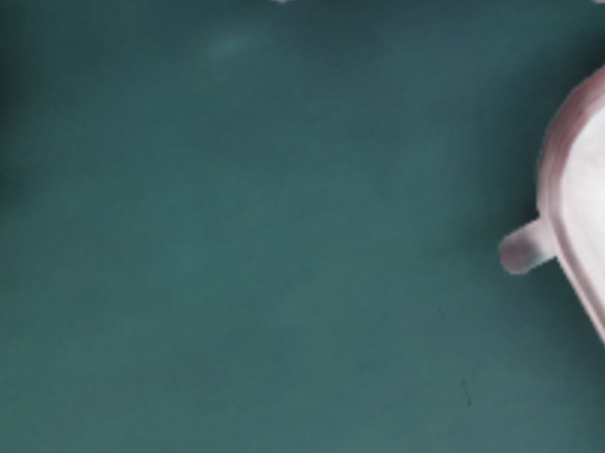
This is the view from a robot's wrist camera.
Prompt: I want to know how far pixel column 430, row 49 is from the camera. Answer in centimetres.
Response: 16.2

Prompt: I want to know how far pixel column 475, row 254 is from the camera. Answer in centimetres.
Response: 16.5

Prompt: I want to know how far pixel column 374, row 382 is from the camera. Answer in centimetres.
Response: 16.7

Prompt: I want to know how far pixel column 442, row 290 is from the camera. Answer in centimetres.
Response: 16.5

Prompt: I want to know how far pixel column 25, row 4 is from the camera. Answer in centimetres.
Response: 16.2

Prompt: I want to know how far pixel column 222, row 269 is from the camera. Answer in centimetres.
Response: 16.6

